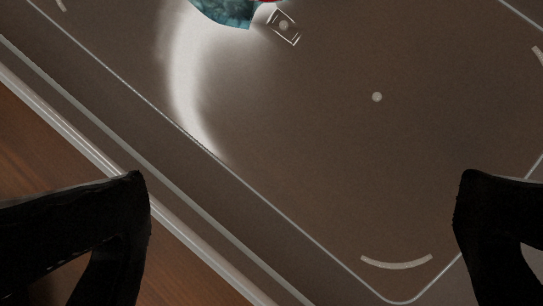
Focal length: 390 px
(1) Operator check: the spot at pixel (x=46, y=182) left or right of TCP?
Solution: left
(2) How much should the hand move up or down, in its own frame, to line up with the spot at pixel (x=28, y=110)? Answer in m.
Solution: down 0.028m
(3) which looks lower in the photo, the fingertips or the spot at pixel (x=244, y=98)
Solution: the fingertips
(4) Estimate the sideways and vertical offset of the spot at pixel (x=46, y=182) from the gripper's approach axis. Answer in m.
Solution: left 0.134m, down 0.063m
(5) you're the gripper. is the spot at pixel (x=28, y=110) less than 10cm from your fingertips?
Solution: no
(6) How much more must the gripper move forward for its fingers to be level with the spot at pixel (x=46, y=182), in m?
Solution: 0.124m
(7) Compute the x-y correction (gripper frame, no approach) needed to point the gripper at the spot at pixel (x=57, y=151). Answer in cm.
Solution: left 12.8cm, down 4.8cm
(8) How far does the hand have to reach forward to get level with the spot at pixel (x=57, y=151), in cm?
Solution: 13.2cm
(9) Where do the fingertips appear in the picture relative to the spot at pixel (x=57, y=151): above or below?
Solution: below
